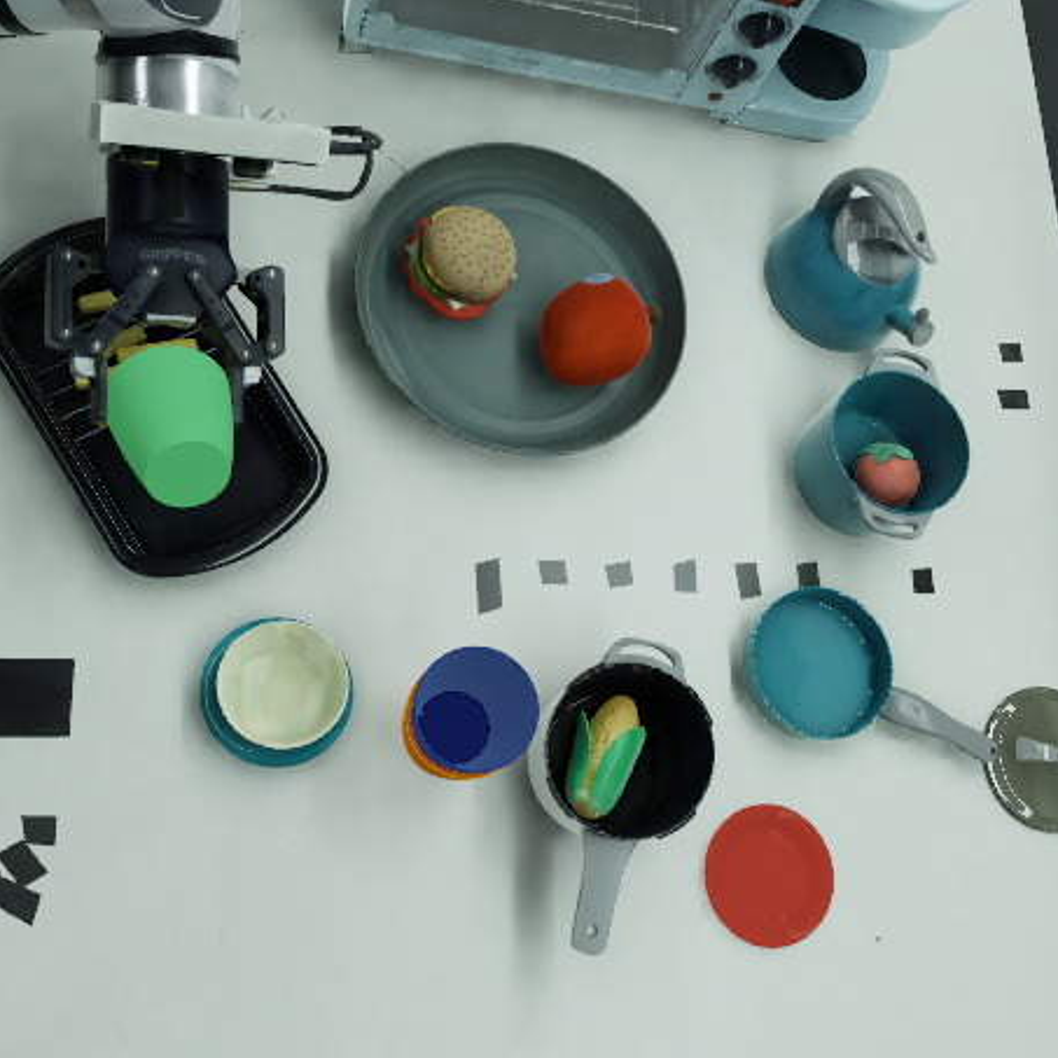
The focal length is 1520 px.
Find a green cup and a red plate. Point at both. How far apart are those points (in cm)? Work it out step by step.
Green cup: at (190, 461), depth ~ 89.6 cm
Red plate: at (757, 900), depth ~ 106.5 cm
Gap across the image ~ 46.1 cm
Depth gap = 106.5 - 89.6 = 16.9 cm
Distance = sqrt(gap across the image**2 + depth gap**2) = sqrt(46.1**2 + 16.9**2) = 49.1 cm
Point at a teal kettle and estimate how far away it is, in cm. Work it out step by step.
Location: (841, 325)
Edge pixels: (851, 168), (851, 352)
Apparent size = 352 - 168 = 184 px
Physical size ~ 14.6 cm
Distance from the camera = focal length * physical size / apparent size = 1520 * 14.6 / 184 = 120.6 cm
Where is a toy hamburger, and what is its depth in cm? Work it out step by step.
Location: (477, 267)
Edge pixels: (420, 219), (499, 298)
Apparent size = sqrt((499 - 420)**2 + (298 - 219)**2) = 112 px
Physical size ~ 8.4 cm
Distance from the camera = focal length * physical size / apparent size = 1520 * 8.4 / 112 = 114.0 cm
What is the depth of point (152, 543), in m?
1.010
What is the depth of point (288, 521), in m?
1.014
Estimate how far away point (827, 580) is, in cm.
116.2
